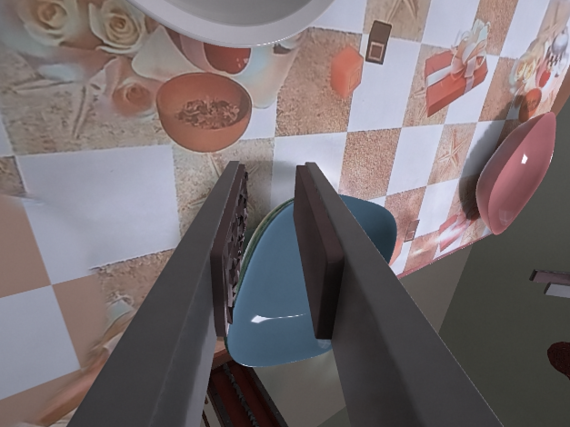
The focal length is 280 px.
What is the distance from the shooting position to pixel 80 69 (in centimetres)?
11.6

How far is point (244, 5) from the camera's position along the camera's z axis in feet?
0.40

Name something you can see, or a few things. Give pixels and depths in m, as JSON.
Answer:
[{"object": "pink square bowl", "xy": [502, 203], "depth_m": 0.446}]

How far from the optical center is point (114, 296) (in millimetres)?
162

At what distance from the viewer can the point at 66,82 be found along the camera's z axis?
4.53 inches

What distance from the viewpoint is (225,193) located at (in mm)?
67

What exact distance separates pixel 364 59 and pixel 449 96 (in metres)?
0.13

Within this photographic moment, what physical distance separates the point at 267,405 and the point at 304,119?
0.81 meters

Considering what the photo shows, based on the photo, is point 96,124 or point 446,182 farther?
point 446,182

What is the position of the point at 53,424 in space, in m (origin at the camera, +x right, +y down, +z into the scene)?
(-0.150, 0.136, 0.169)

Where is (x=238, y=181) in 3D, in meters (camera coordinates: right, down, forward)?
(-0.013, -0.009, 0.077)

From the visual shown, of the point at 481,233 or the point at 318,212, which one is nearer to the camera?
the point at 318,212

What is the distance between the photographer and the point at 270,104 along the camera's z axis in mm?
176

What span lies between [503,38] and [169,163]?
346 mm

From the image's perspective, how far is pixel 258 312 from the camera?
0.754ft

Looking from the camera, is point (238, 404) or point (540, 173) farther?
point (238, 404)

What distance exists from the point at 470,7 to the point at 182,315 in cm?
33.2

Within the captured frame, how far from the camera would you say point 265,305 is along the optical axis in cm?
23.3
